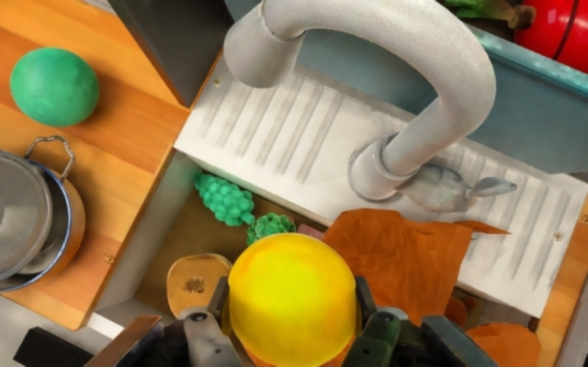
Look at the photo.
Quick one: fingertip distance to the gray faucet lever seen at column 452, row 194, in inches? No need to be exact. ~5 inches
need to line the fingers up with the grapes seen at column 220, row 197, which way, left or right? Left
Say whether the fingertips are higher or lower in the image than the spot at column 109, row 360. Higher
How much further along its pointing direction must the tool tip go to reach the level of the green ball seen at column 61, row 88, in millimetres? ~107 millimetres
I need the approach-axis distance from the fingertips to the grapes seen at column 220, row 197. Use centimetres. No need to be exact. ~20 centimetres
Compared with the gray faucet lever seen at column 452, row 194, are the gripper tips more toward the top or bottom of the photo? Bottom
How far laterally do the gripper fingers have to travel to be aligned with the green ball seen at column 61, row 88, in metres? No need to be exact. Left: 0.17 metres
